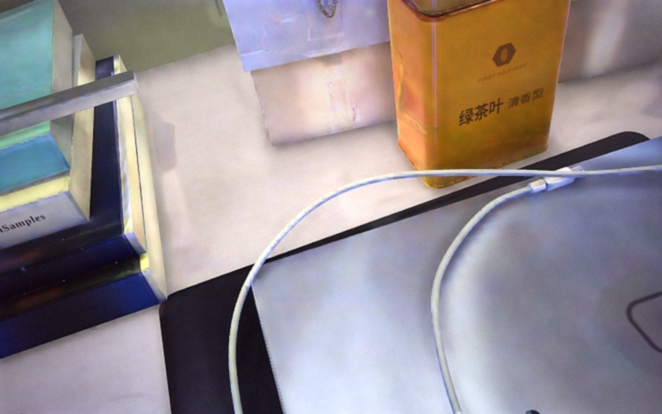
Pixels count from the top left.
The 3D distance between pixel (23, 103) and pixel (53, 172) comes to 4 cm.
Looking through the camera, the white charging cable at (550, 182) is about 29 cm away.
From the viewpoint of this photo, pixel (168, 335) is 29 cm away.
